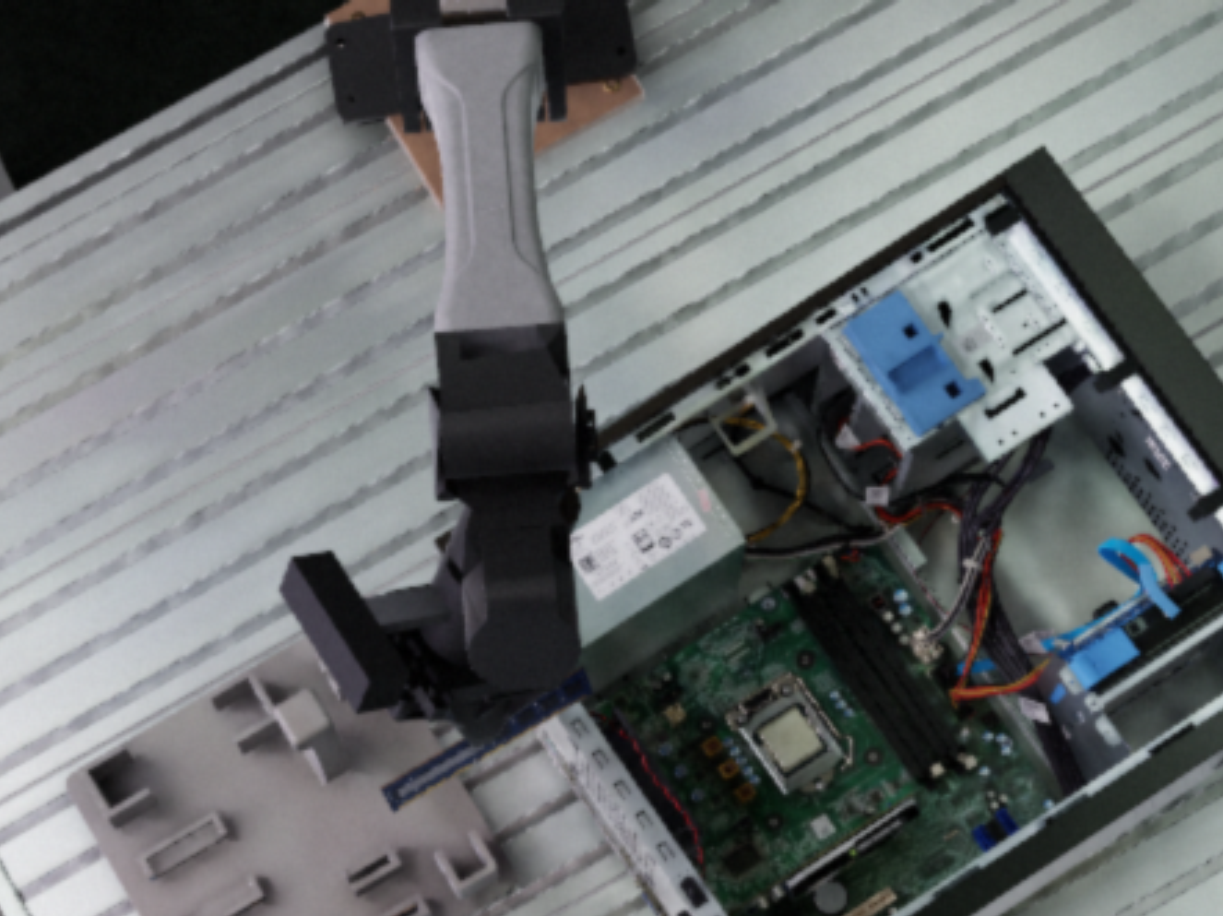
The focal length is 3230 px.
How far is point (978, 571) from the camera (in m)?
1.999
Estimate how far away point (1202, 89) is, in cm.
212.6
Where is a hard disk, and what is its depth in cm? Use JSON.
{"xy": [1155, 637], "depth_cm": 189.1}
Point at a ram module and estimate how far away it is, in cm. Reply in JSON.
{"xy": [540, 709], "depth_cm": 183.2}
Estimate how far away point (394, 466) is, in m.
2.098
